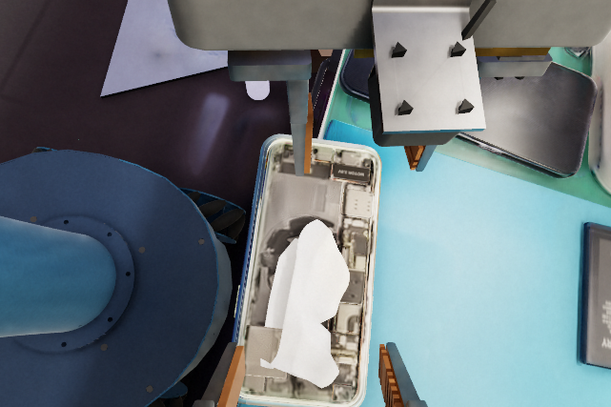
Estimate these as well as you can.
The surface at (427, 396) is the target. How far do I shift sideways and vertically to align (centimeters)? Number only. Positive means right and up.
6.3, -4.6

Check whether the black phone battery near (606, 347) sits less than 7.1 cm away from the jaw tips.
no

Is the surface at (609, 383) to the gripper's left or to its right?
right

How far would the fingers have to move in a straight line to touch the white wipe near (312, 283) (centimeters)? Number only.
4.2

